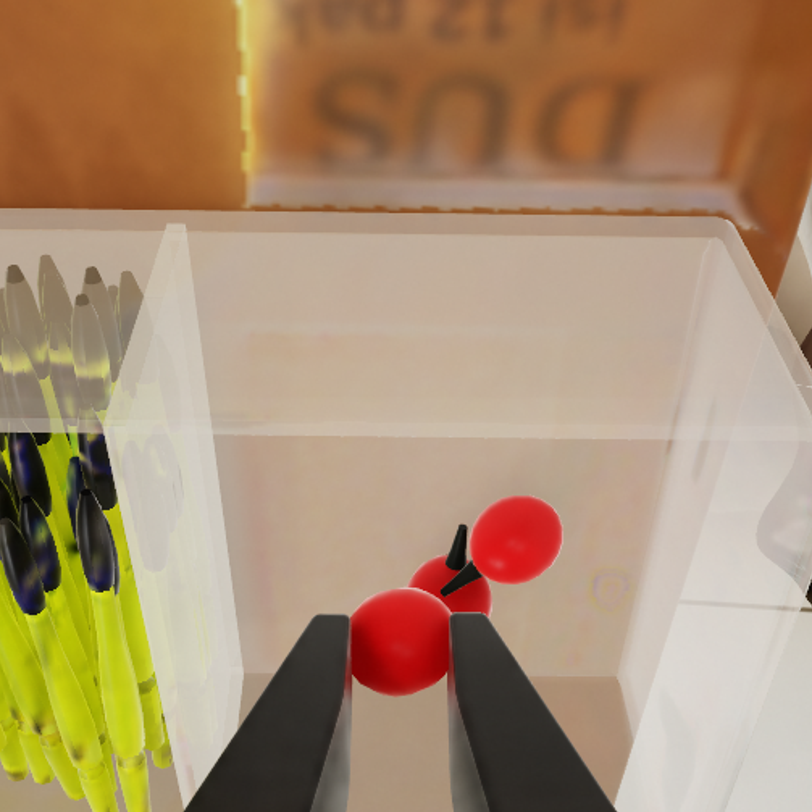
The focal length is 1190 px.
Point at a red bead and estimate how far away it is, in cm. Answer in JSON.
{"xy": [397, 665], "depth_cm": 12.7}
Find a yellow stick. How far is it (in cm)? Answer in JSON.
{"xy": [134, 765], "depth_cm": 15.2}
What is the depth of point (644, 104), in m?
0.122
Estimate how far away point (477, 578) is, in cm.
15.5
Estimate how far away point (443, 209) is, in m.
0.131
